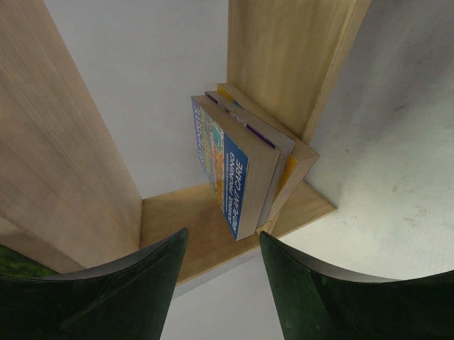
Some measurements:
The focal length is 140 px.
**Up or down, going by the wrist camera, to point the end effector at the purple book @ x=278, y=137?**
up

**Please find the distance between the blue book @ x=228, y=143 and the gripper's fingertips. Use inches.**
2.9 in

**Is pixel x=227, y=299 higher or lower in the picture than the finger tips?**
lower

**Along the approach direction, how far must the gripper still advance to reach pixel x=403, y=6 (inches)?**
7.8 in

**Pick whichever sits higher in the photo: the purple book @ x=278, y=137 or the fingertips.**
the purple book @ x=278, y=137

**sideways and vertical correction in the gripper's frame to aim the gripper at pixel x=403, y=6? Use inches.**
9.4 in to the right; 7.6 in up

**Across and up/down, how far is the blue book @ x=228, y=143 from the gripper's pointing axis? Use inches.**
0.2 in to the right; 2.3 in up

